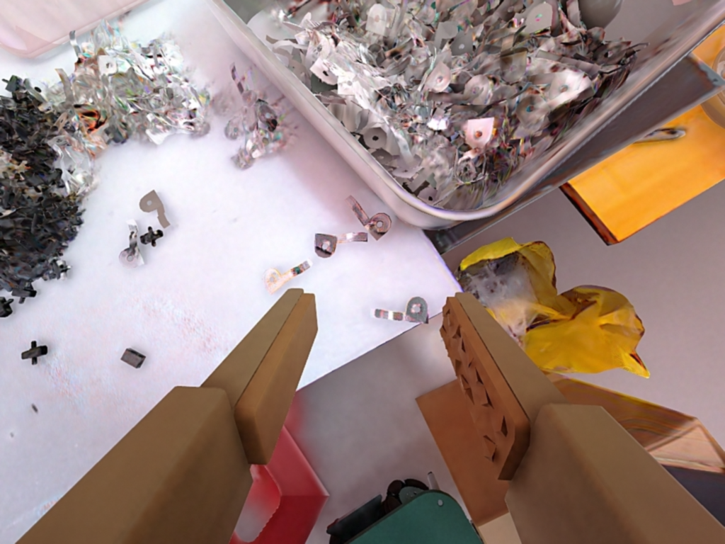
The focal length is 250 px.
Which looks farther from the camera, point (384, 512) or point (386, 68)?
point (384, 512)

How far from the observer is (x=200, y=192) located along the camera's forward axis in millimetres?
131

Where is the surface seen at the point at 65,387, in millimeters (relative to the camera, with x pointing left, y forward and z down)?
(141, 117, 55)

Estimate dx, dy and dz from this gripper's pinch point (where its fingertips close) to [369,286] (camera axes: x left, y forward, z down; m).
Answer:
(0.001, 0.049, -0.004)

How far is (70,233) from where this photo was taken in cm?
13.1

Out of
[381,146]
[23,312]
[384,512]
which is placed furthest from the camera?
[384,512]

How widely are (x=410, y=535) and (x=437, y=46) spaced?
0.811 m

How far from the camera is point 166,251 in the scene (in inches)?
4.98

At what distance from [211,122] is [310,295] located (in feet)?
0.450

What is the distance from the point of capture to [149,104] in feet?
0.457

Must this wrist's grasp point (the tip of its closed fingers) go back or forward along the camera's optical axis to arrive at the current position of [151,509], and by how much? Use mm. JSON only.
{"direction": "back", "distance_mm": 45}

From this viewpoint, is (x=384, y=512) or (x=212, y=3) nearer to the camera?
(x=212, y=3)

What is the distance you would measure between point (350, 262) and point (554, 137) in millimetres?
110

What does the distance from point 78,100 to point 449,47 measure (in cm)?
21.2

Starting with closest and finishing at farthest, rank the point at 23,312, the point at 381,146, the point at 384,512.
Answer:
the point at 381,146
the point at 23,312
the point at 384,512

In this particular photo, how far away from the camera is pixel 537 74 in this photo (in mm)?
103

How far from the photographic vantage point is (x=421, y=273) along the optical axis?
0.115 m

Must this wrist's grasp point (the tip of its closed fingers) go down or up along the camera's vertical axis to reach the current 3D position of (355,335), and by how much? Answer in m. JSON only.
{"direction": "down", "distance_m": 0.018}

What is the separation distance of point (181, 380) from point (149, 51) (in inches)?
7.44

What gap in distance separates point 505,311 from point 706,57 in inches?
21.91

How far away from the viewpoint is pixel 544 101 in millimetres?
101

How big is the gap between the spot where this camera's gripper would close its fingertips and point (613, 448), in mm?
47

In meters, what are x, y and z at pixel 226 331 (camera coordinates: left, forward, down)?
(0.064, 0.117, 0.028)

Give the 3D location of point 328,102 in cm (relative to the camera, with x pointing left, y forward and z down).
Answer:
(1.5, 10.9, -7.5)

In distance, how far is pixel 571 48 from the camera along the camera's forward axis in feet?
0.352

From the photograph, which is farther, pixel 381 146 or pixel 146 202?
pixel 146 202

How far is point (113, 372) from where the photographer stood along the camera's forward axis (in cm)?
11.7
